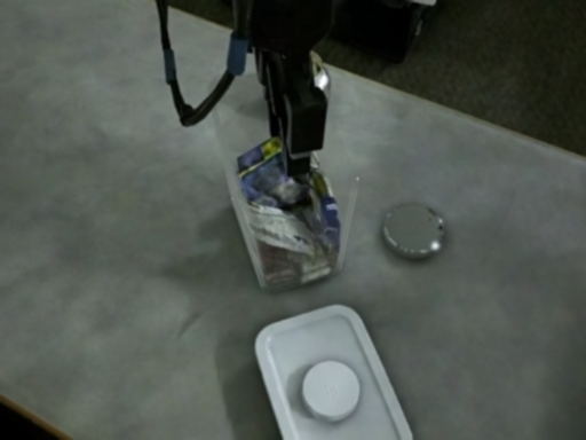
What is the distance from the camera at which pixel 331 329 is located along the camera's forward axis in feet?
2.029

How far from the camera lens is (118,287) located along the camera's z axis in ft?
2.226

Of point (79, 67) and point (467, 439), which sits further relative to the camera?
point (79, 67)

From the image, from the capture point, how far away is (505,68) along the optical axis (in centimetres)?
150.5

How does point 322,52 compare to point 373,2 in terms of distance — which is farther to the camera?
point 322,52

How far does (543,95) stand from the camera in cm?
145.4

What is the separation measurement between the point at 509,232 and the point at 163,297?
380mm

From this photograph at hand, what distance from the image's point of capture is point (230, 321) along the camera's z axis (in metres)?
0.656

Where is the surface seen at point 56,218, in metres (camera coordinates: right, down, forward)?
(-0.264, -0.002, 0.729)

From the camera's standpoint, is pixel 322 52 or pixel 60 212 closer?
pixel 60 212

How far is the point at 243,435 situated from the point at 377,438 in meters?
0.122

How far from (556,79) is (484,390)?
1.076 meters

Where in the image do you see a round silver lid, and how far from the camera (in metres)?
[420,224], 0.706 metres

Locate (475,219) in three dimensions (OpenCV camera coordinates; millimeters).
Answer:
(203, -1, 725)

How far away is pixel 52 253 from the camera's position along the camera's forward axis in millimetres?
702

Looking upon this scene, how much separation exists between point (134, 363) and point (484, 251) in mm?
381

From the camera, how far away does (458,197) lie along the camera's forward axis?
0.742 m

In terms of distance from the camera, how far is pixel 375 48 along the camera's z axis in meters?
1.504
